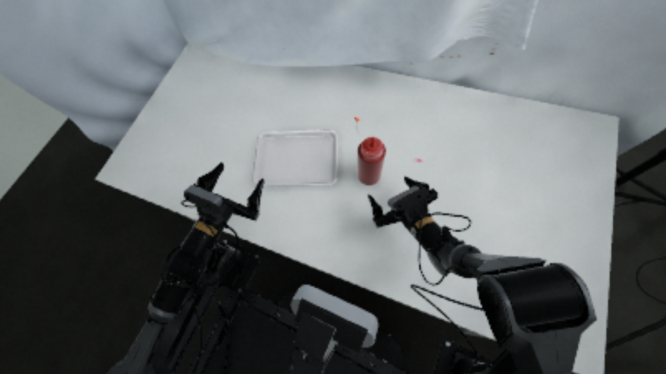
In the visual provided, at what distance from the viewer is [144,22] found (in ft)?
3.593

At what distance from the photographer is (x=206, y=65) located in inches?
44.20

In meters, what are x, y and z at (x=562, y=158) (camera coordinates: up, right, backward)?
(0.080, 0.616, -0.900)

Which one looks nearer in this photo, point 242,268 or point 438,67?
point 242,268

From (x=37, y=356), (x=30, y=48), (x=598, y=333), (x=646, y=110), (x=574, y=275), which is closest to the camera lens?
(x=574, y=275)

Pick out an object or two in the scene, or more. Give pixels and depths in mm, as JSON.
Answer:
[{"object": "red sauce bottle", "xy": [365, 164], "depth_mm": 778}, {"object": "white tray", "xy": [297, 153], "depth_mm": 949}]

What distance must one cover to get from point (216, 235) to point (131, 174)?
0.573 metres

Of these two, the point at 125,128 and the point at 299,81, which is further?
the point at 125,128

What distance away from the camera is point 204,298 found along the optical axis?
78.1 centimetres

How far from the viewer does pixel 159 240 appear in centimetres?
163.4

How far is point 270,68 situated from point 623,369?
5.927 feet

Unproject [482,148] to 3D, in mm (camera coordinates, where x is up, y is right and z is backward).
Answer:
(113, 422, -924)

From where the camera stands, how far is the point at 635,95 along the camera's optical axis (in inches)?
34.13

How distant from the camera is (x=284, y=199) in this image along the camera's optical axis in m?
0.895

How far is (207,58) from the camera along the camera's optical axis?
1.135m

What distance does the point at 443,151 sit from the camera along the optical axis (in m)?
0.927

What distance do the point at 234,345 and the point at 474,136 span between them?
879 mm

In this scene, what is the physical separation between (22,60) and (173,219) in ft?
3.162
